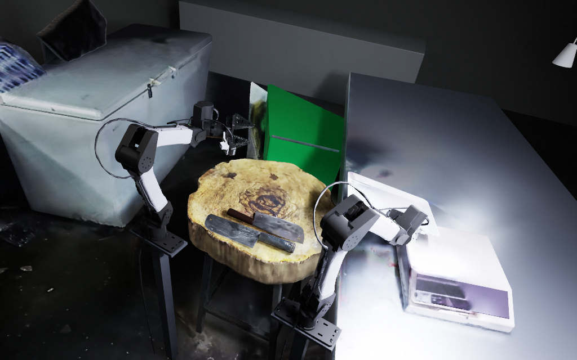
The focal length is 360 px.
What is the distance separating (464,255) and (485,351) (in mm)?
326

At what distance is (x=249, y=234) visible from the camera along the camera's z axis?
136.3cm

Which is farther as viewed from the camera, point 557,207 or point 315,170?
point 315,170

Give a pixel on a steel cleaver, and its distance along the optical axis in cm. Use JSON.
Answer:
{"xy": [292, 234], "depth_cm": 141.2}

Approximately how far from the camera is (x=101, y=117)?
6.166ft

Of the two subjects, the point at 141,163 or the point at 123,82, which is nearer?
the point at 141,163

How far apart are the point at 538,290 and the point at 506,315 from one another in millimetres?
306

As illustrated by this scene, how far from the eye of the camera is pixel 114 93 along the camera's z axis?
201.6cm

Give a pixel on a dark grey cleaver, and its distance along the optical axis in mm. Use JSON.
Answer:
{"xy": [251, 238], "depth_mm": 1350}

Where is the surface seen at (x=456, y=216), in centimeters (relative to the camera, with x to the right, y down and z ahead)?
(78.4, 17.2, 165.9)

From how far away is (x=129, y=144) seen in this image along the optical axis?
106.0 centimetres

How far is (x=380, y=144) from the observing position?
2145 mm

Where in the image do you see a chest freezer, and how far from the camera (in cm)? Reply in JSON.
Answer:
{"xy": [85, 77], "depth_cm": 212.5}

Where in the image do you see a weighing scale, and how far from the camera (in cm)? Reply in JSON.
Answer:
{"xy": [453, 261], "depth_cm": 127.6}

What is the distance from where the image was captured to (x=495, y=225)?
164.4 cm

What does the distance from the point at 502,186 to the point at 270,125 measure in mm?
1815

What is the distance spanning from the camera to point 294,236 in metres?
1.408

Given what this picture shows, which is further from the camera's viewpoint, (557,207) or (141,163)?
(557,207)

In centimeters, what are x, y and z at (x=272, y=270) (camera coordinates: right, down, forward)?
(-6.0, 33.7, 132.9)

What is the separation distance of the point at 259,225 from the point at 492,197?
124.2 centimetres

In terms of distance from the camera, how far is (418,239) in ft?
4.414
